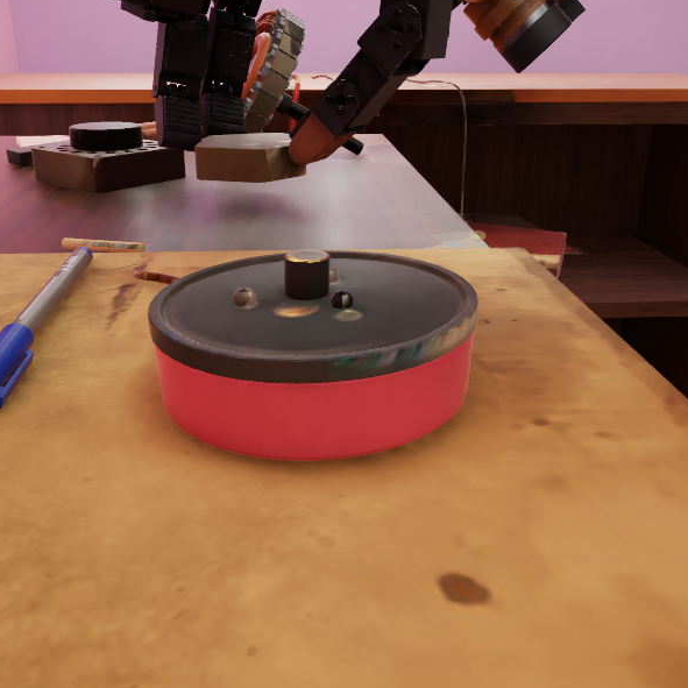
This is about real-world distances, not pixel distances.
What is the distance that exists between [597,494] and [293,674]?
0.266 ft

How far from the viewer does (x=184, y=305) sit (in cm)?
20.1

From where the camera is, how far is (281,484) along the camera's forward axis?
0.553 feet

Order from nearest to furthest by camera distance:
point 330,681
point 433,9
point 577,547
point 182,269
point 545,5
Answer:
point 330,681, point 577,547, point 182,269, point 433,9, point 545,5

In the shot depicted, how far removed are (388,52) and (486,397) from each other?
0.704ft

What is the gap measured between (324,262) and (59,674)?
0.114m

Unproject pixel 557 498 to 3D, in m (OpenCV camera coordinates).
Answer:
(0.046, 0.033, 0.164)

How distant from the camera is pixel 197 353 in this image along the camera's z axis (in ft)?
0.561

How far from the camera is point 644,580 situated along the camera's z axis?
14.0 cm

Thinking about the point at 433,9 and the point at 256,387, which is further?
the point at 433,9

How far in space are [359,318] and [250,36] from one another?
0.326 meters

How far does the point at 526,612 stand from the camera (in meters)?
0.132

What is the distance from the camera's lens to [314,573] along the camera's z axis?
14.1cm

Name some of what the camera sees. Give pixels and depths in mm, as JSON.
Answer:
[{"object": "thick dark disc", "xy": [116, 137], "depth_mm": 492}, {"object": "round pink container", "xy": [435, 384], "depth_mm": 179}, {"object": "brown pentagonal block", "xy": [242, 149], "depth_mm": 404}]

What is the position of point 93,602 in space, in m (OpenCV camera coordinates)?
(-0.044, 0.046, 0.134)

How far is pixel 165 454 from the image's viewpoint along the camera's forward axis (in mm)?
180

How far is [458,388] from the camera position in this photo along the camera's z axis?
0.189m
